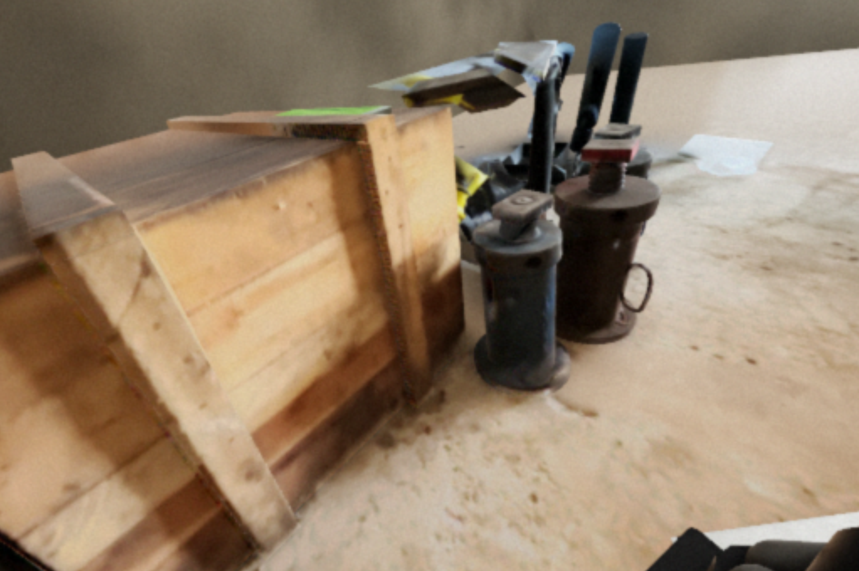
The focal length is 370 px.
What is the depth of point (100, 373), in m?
0.264
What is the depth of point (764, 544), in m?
0.226
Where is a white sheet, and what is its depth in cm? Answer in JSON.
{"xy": [711, 153], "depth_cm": 111.3}
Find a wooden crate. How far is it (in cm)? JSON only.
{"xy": [199, 311], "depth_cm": 30.1}
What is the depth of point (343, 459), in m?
0.489
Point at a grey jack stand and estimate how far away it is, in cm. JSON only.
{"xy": [508, 266], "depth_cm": 46.5}
